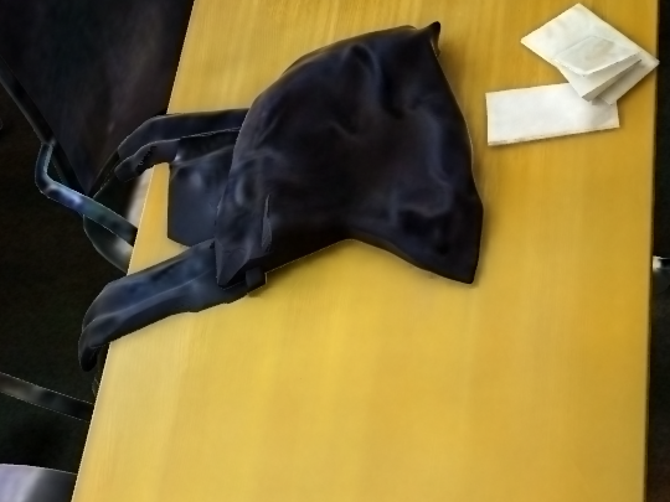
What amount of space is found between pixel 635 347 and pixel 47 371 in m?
1.544

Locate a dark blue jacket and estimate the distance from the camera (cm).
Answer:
(251, 180), 313.3 cm

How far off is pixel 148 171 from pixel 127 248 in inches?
7.09

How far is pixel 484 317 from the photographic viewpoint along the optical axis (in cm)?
294.1

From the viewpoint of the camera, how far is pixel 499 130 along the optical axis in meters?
3.178

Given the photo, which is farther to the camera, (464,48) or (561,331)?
(464,48)

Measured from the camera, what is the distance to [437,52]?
330.7cm

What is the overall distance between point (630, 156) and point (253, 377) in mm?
638

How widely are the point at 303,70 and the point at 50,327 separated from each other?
3.651 ft

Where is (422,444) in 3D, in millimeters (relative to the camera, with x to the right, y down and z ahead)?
(115, 254, 2812)

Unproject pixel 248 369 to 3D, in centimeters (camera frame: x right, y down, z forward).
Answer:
(-11.9, 16.4, 296.5)

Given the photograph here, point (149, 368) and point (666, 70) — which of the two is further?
point (666, 70)

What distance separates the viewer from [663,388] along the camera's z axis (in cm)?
373.2

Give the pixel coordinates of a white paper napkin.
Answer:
[556,101]

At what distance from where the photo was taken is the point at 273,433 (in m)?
2.878

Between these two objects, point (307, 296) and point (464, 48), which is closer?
point (307, 296)

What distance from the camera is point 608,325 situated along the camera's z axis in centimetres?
288.5

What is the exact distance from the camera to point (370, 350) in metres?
2.944

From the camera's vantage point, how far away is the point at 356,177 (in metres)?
3.121
